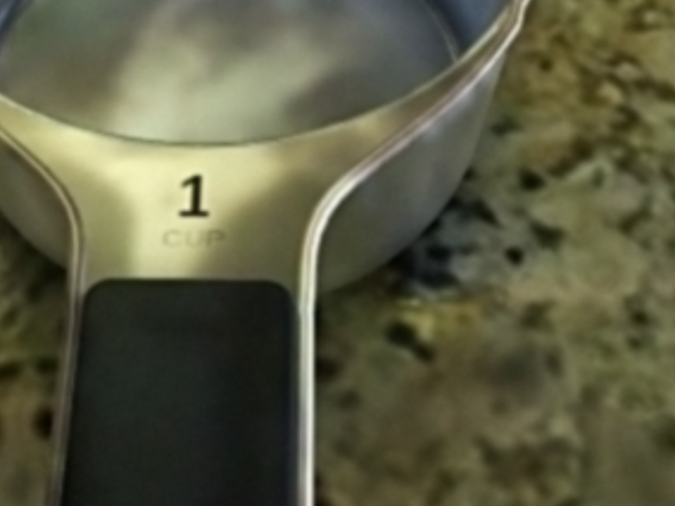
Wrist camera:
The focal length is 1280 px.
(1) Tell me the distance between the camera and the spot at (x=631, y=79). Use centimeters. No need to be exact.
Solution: 21
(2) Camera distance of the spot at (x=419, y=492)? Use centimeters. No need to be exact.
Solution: 17
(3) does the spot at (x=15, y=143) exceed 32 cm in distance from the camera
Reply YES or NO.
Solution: NO
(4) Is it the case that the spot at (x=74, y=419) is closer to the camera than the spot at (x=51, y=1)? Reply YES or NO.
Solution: YES
